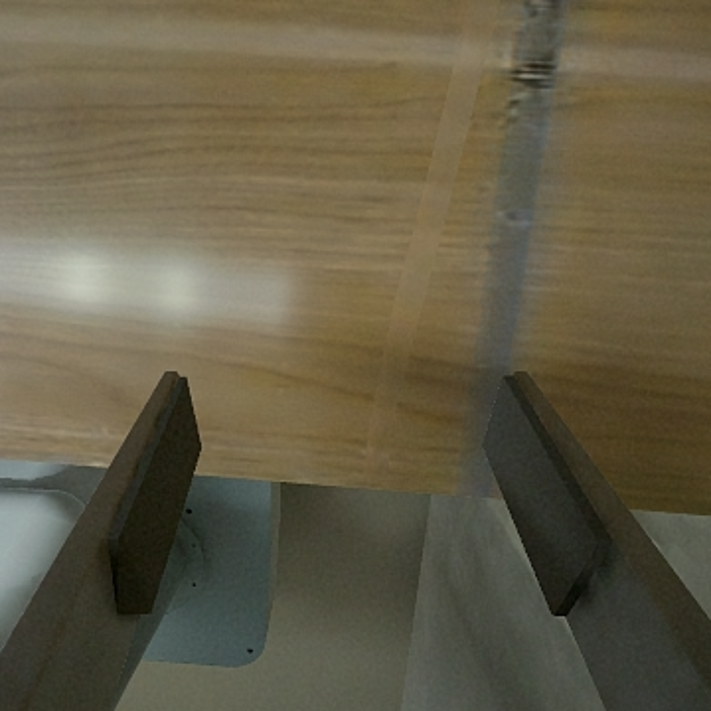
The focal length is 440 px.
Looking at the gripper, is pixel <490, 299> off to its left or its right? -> Right
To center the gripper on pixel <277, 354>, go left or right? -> Left
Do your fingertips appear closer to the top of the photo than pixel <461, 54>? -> No
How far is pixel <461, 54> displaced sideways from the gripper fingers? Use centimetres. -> Right by 5.6 cm
